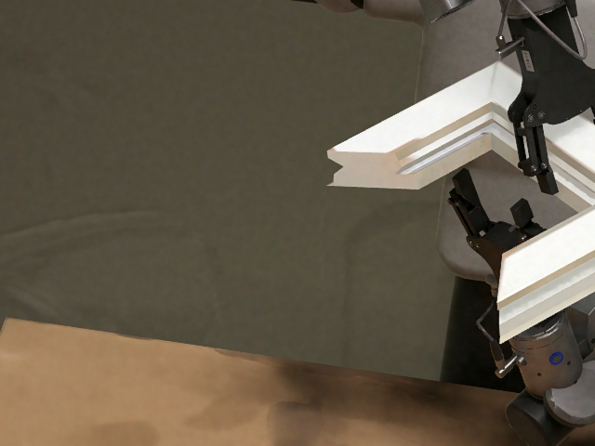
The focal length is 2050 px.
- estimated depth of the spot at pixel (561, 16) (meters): 1.6
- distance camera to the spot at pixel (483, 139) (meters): 1.7
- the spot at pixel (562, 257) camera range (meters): 1.6
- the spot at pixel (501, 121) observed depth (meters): 1.7
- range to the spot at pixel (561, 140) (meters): 1.7
